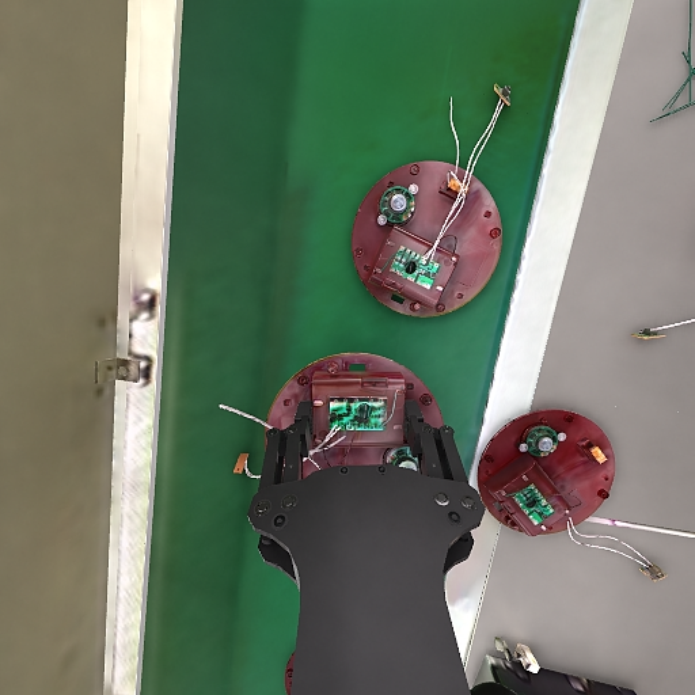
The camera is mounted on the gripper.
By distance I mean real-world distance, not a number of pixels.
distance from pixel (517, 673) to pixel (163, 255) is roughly 52.8 centimeters
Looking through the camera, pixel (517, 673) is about 26.4 centimeters away.
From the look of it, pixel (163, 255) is 22.6 centimeters from the camera.
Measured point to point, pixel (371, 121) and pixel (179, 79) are 16.1 centimeters apart.
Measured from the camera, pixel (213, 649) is 28.3 centimeters away.
